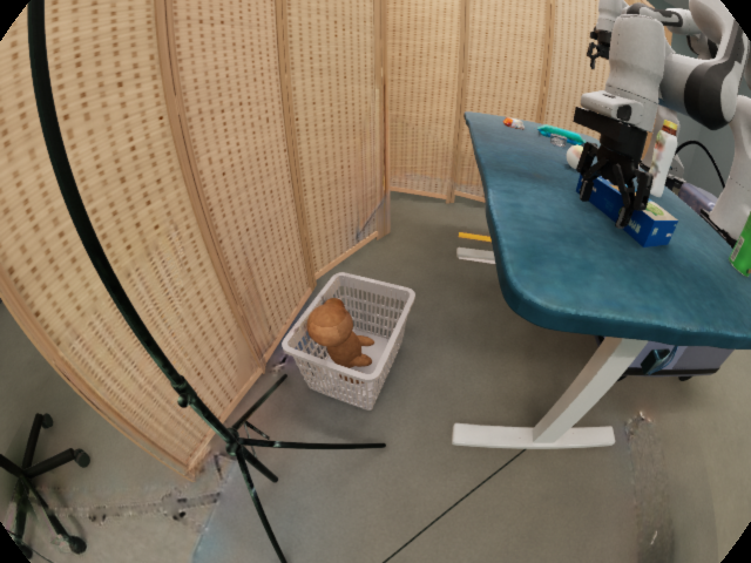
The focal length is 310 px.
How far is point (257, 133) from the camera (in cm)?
78.7
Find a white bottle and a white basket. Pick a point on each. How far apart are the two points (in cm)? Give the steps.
White bottle: pixel (667, 149), depth ≈ 47.3 cm
White basket: pixel (381, 364), depth ≈ 78.5 cm
Offset in the image plane ≈ 90.8 cm
Depth offset = 78.5 - 47.3 = 31.2 cm
Total distance = sqrt(offset in the image plane^2 + depth offset^2) = sqrt(90.8^2 + 31.2^2) = 96.0 cm
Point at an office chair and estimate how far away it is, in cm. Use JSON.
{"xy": [74, 455], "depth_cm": 58.5}
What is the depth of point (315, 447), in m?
0.648
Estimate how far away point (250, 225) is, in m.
0.866
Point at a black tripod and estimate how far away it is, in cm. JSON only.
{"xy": [63, 173], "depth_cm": 16.7}
